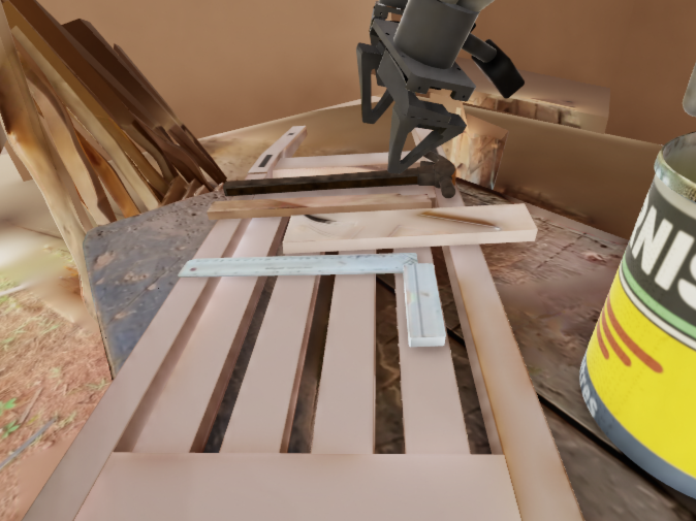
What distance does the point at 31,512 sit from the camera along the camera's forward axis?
275 mm

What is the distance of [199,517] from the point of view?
0.26 metres

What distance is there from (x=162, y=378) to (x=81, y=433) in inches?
2.77

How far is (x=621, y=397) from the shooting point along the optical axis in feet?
0.98

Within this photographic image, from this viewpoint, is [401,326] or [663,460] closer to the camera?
[663,460]

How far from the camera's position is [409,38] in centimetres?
33.3

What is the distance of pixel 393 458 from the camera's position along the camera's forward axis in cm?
28.3

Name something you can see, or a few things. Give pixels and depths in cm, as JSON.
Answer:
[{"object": "leaning timber", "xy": [82, 108], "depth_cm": 113.7}, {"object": "leaning beam", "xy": [71, 149], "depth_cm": 103.5}, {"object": "pale board", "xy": [298, 227], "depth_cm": 52.6}, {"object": "try square", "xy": [424, 282], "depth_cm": 41.8}]

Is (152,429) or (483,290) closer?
(152,429)

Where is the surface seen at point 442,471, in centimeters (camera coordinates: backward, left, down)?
(-27.3, -6.2, 13.8)

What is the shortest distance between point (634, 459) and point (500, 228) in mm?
260

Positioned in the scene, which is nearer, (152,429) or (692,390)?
(692,390)

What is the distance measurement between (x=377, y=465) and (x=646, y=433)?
7.29 inches

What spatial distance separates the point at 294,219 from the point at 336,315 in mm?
184

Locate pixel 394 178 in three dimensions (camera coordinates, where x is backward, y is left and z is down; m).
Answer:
(-0.620, -0.071, -0.123)

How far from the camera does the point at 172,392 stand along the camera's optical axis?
0.35 meters

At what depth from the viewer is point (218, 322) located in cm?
41.4

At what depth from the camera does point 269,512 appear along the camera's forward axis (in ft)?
0.86
